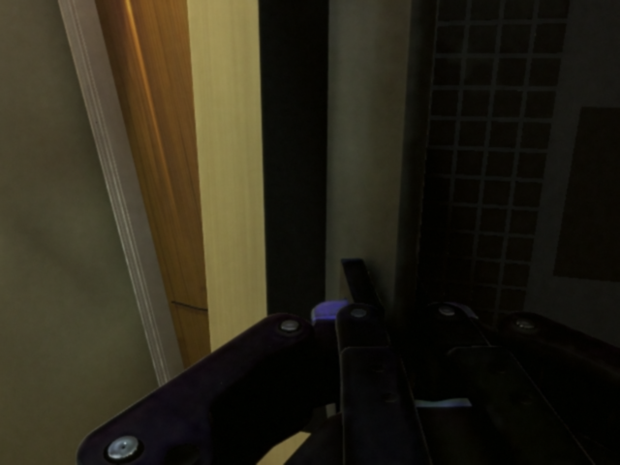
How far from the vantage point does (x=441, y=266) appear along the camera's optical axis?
0.345m

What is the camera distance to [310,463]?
0.082 meters

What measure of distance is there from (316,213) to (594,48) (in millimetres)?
206

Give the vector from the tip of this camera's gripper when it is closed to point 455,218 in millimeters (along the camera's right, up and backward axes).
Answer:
(77, 28, -161)

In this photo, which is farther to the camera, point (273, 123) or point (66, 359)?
point (66, 359)

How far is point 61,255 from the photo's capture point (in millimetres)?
1211

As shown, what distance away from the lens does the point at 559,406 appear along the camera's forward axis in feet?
0.402

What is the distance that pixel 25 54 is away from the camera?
45.02 inches

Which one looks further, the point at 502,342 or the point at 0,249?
the point at 0,249

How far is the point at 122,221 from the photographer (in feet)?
4.694

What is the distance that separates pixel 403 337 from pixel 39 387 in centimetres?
123.3

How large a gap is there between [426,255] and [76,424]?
119.5 centimetres

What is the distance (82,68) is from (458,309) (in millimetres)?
1425

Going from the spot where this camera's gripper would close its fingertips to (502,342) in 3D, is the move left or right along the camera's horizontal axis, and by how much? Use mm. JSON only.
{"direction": "right", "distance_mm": 26}

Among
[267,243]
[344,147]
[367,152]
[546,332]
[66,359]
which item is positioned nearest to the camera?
[546,332]

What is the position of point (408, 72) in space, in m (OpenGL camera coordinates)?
(0.021, 0.035, -0.106)

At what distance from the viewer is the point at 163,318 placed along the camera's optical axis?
1.589m

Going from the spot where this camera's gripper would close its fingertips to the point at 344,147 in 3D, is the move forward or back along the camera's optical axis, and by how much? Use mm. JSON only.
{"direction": "forward", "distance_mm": 59}

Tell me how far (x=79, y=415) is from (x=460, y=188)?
4.064ft

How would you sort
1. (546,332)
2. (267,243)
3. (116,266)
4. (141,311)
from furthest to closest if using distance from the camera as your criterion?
(141,311) → (116,266) → (267,243) → (546,332)

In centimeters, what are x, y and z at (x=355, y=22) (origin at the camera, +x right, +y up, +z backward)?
(1.7, 8.1, -18.9)

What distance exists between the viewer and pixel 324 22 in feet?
1.090

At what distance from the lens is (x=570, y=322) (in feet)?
1.098

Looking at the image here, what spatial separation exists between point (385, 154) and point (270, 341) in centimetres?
5.8

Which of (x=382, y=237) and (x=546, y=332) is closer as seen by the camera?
(x=546, y=332)

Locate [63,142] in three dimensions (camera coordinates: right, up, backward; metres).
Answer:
(-0.624, 0.227, -1.240)

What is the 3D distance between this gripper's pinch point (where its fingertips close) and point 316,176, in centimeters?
20.4
